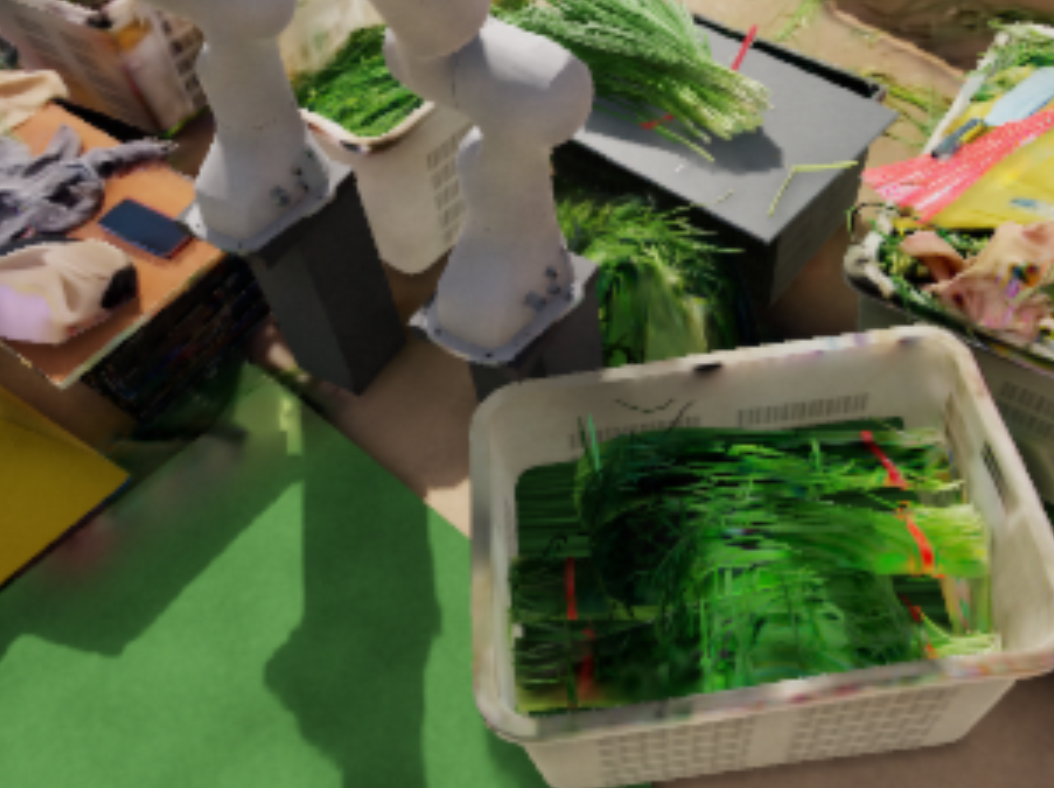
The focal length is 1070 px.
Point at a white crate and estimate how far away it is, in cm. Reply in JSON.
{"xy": [737, 394], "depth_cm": 145.6}
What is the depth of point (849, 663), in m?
1.237
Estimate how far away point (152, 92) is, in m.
2.220
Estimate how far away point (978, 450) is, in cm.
135.7
